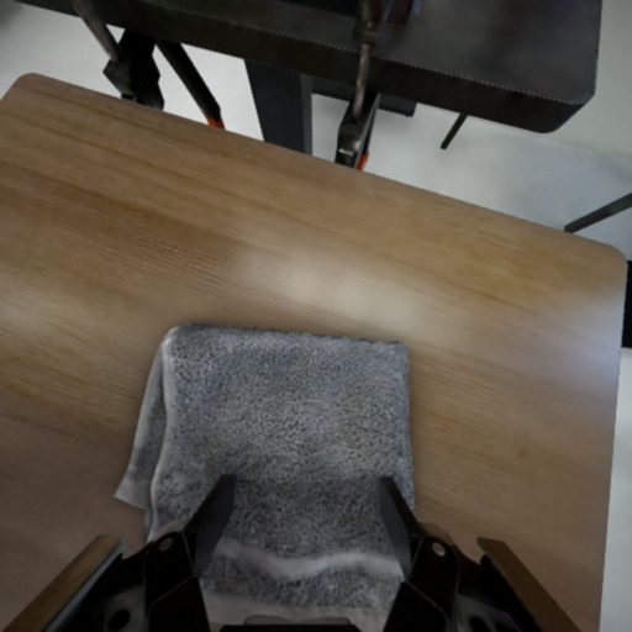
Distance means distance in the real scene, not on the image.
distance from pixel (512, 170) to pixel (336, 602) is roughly 65.5 in
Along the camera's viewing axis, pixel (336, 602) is 4.3 in out.
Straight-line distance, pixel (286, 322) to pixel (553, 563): 10.0 in.
